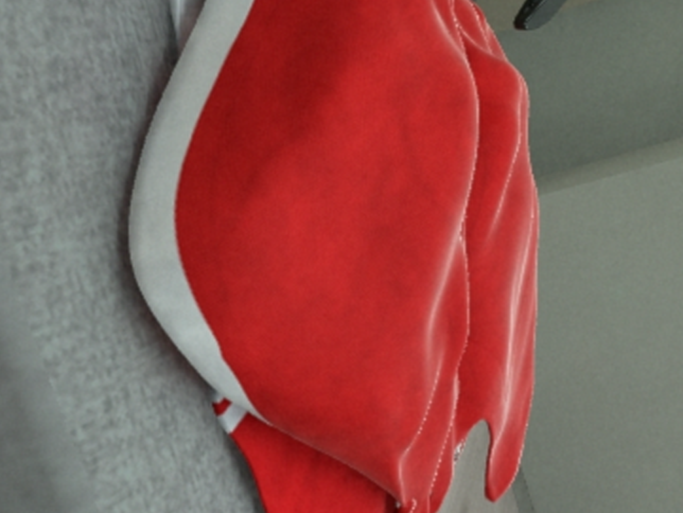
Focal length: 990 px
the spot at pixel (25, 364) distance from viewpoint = 0.248 m
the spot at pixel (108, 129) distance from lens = 0.276 m
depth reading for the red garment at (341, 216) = 0.282 m
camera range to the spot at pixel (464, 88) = 0.314 m
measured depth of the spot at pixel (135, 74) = 0.289 m
